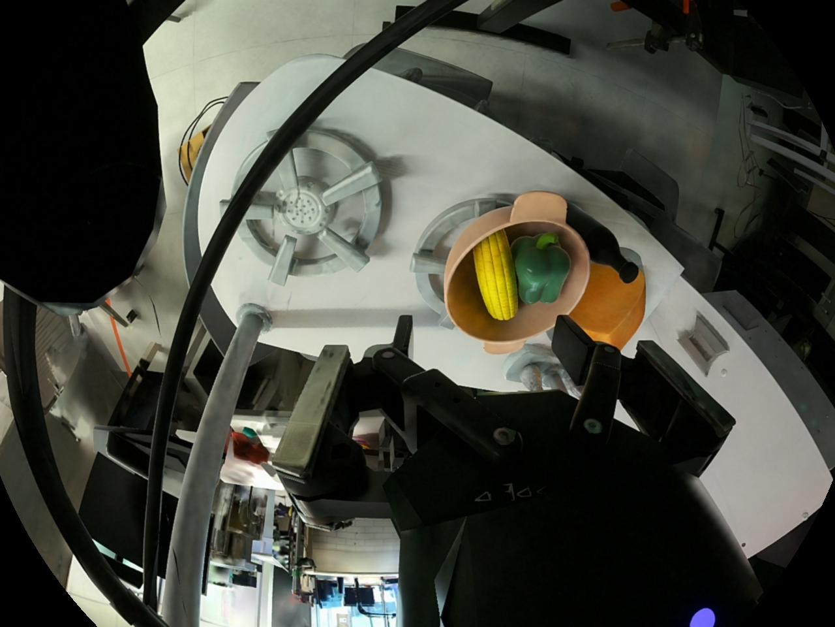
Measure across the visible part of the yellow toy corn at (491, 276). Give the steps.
True size ≈ 3.0 cm
Opposite edges: (477, 279), (514, 272)
Size in the image = sqrt((514 - 477)^2 + (279 - 272)^2) = 38 px
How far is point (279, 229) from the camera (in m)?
0.249
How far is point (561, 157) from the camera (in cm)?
62.8
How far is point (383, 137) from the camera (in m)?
0.213
